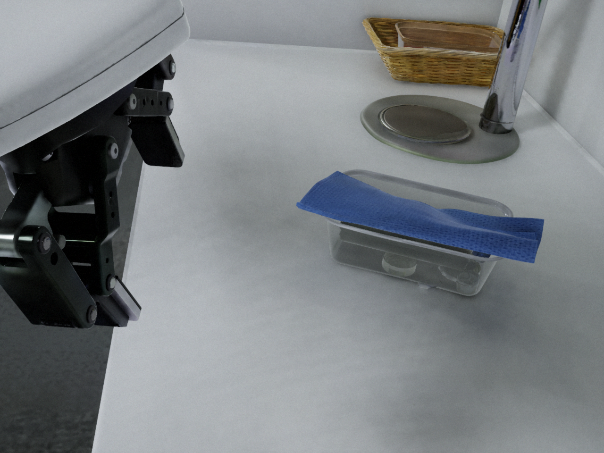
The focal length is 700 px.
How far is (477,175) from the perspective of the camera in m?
0.85

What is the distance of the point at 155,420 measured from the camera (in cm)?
48.0

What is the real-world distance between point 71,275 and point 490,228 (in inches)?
17.68

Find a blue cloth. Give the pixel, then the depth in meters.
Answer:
(484, 235), 0.537 meters

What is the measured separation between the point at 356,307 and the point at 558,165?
434mm

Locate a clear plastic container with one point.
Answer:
(366, 245)

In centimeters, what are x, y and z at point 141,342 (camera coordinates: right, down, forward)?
(-12.4, 9.0, 54.3)

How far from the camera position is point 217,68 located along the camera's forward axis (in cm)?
108.4

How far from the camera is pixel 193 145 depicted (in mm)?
847

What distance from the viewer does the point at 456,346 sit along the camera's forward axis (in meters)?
0.58

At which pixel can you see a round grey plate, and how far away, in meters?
[404,120], 0.957 meters

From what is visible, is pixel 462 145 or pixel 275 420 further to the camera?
pixel 462 145

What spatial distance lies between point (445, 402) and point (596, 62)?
0.60m

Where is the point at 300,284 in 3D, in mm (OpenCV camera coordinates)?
(-1, 52, 629)

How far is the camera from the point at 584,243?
2.427ft

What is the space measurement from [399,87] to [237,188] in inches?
17.01

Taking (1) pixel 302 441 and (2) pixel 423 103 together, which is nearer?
(1) pixel 302 441

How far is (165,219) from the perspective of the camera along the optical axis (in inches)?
27.48

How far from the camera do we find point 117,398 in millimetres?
493

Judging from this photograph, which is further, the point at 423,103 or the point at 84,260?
the point at 423,103
